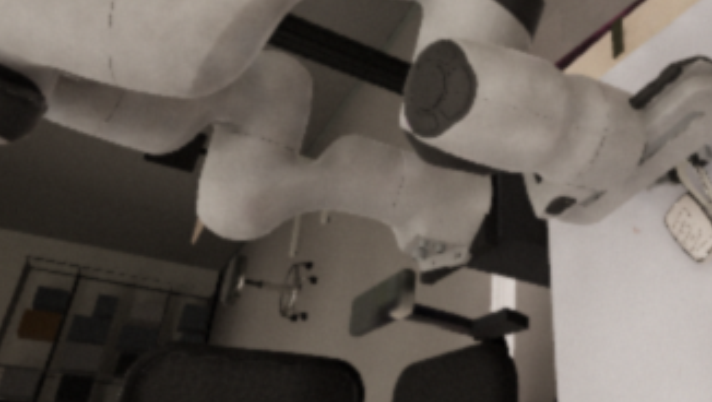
* **pixel column 326, row 361 distance to camera:** 144.1cm
* **depth order pixel column 86, row 64 vs pixel column 359, row 49 - farther:** pixel column 359, row 49
* **the white key fob at column 689, row 223 depth estimate:** 50.0cm
* **farther item, pixel column 223, row 116 vs pixel column 531, row 184:** pixel column 223, row 116
* **pixel column 566, row 191 distance to camera:** 46.0cm
* **camera depth of pixel column 573, row 396:** 61.1cm
* **point-to-point distance pixel column 573, row 396–the white key fob at column 689, row 223:** 23.5cm
* **Euclidean pixel column 359, row 49–pixel column 326, row 361:** 99.2cm
